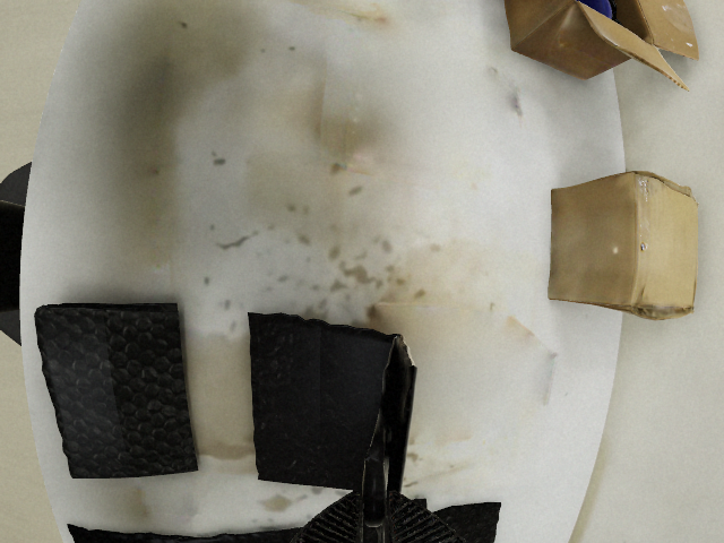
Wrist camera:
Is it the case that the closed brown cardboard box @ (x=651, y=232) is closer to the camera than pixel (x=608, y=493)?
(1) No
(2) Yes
2
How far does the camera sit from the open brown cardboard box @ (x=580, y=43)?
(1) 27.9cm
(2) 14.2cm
1
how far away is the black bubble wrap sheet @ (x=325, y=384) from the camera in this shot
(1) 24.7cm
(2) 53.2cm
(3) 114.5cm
1
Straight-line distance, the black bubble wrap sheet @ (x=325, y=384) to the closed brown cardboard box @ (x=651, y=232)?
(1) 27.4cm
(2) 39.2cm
1
